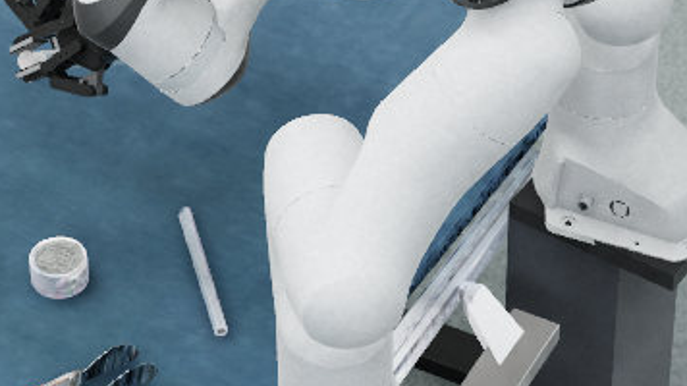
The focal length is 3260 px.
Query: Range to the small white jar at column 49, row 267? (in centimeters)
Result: 341 cm
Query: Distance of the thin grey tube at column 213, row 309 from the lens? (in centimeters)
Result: 339 cm
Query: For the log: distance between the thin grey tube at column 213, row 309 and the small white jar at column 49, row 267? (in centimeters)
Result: 18 cm
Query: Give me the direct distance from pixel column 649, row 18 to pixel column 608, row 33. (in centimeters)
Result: 4 cm
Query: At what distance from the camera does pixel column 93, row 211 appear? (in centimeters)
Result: 351 cm
